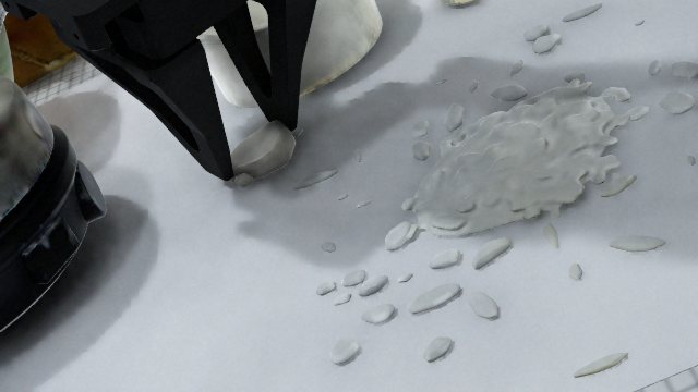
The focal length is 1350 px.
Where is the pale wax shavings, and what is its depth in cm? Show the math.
Location: (555, 125)
Edges: (413, 211), (610, 130)
Size in the image = √((610 − 413)² + (211 − 130)²) = 213 px
True size ≈ 6.6 cm
Distance from the camera = focal length × true size / size in the image = 1350 × 6.6 / 213 = 41.8 cm
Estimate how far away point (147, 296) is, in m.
0.457
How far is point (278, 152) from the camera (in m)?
0.491
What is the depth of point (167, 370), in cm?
41.3
